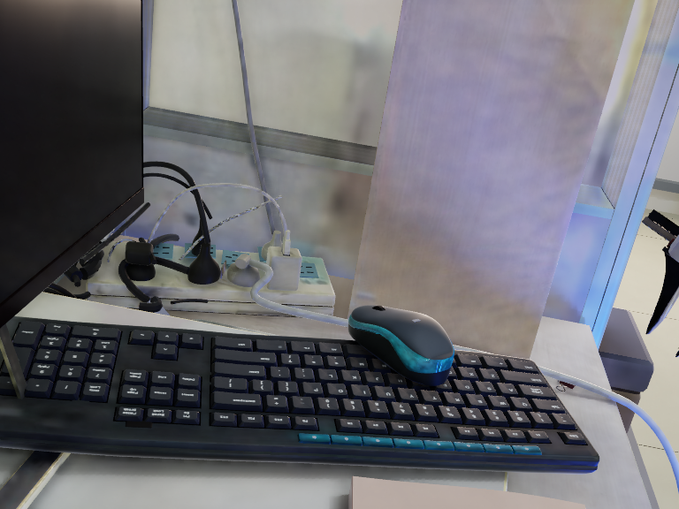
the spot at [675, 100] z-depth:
85 cm
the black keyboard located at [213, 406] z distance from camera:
56 cm
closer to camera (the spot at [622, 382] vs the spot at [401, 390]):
The spot at [401, 390]
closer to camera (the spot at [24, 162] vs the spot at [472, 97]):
The spot at [24, 162]
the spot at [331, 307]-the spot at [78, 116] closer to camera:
The spot at [78, 116]
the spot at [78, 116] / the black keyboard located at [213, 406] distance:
23 cm
